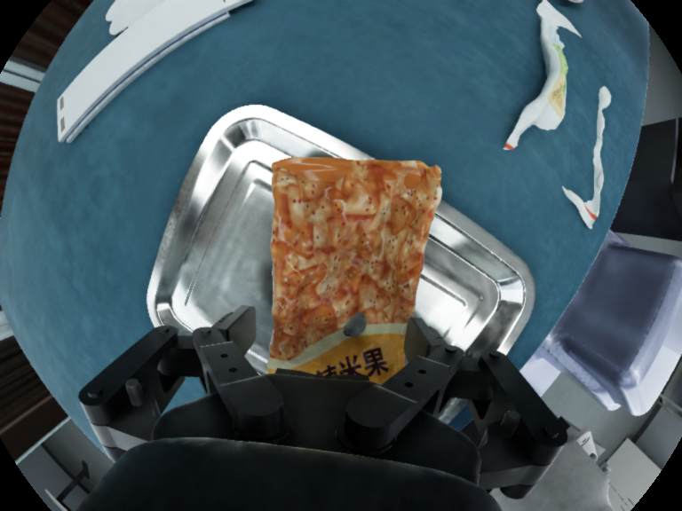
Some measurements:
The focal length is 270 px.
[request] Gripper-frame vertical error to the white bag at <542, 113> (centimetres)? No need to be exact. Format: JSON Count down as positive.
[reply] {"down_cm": -14}
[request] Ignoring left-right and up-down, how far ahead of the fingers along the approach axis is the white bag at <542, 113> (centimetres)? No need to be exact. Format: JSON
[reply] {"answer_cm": 1}
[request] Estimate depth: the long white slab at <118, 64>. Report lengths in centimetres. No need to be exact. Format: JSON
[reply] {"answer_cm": 13}
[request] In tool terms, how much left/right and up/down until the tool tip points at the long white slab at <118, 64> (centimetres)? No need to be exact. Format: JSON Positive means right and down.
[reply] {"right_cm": -19, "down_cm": -21}
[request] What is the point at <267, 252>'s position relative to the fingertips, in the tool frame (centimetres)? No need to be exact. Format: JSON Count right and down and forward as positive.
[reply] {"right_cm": -4, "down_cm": -4, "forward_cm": 2}
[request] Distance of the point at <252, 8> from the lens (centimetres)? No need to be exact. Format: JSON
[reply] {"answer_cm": 14}
